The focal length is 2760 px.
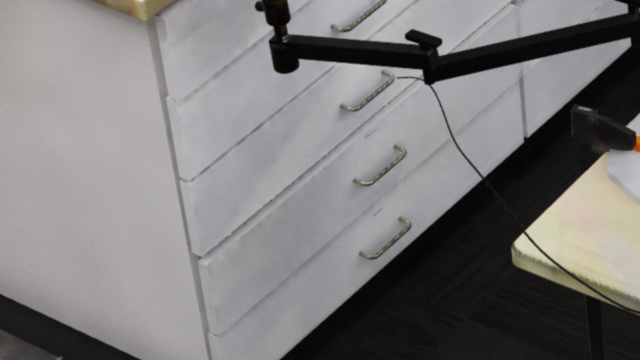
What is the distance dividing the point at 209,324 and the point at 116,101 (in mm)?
381

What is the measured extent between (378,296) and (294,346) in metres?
0.29

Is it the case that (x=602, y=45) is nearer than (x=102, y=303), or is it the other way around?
(x=102, y=303)

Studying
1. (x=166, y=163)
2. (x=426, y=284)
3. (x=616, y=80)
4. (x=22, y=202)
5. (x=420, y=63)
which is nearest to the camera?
(x=420, y=63)

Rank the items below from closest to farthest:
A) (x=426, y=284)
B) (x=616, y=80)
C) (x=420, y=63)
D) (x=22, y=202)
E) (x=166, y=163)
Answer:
(x=420, y=63) < (x=166, y=163) < (x=22, y=202) < (x=426, y=284) < (x=616, y=80)

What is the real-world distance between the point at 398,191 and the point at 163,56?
2.222ft

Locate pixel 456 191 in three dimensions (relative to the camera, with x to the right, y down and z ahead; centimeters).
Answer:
(22.0, 1.9, 445.6)

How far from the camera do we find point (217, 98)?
3.87 m

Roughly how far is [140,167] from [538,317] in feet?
2.59

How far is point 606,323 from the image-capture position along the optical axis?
14.306ft

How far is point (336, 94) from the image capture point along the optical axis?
4.10m

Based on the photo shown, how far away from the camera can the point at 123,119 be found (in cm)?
390.2

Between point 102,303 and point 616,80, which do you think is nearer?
point 102,303

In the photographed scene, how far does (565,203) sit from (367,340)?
3.534 ft

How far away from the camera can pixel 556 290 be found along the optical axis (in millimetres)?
4439

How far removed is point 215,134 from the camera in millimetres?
3898

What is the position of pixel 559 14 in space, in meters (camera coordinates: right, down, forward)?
(0.394, -0.273, 4.537)

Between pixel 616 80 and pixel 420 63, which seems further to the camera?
pixel 616 80

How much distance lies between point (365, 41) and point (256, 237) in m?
0.99

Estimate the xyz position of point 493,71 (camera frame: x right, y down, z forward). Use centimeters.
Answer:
(27.7, -17.4, 440.9)

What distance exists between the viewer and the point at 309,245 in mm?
4160

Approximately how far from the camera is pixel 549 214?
11.004 feet

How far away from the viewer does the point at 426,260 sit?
14.890 feet
